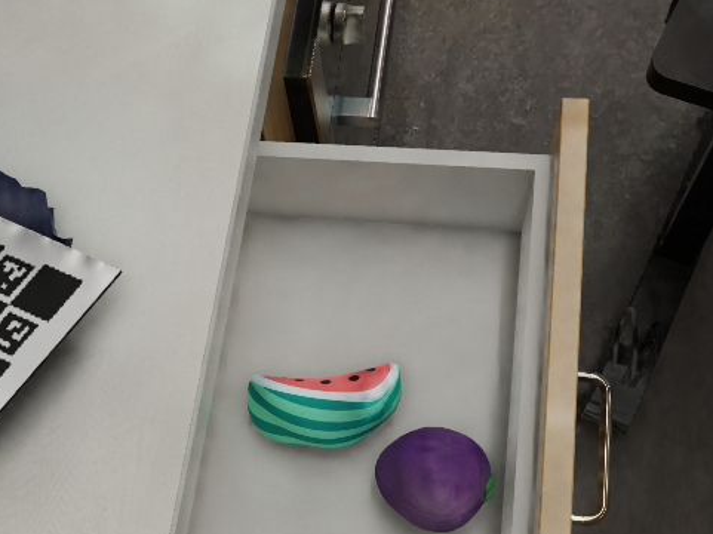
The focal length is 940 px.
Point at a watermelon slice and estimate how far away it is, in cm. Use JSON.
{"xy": [346, 413], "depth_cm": 67.8}
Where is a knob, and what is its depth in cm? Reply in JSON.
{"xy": [346, 24], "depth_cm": 90.3}
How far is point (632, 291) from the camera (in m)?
1.47
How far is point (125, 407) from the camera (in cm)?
58.3
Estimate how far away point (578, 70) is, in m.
1.64
